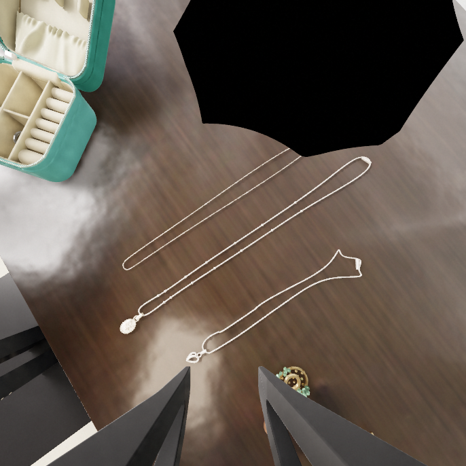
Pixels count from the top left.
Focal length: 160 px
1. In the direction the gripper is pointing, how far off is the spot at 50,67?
about 4.7 centimetres
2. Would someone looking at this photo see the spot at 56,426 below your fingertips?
yes
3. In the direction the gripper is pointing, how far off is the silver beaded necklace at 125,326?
about 5.9 centimetres
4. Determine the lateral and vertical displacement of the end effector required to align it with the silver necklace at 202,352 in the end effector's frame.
left by 1.8 centimetres and down by 2.3 centimetres
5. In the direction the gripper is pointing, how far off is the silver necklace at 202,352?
about 5.9 centimetres
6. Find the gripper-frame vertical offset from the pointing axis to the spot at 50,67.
up by 24.3 centimetres
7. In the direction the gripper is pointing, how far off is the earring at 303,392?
about 5.3 centimetres
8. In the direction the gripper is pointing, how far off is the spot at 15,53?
about 4.7 centimetres
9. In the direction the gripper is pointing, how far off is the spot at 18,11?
about 4.8 centimetres
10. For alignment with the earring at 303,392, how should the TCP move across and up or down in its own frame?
right by 7.4 centimetres and down by 5.5 centimetres
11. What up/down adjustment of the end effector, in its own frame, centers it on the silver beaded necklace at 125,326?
up by 0.1 centimetres
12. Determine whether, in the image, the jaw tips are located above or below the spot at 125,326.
below
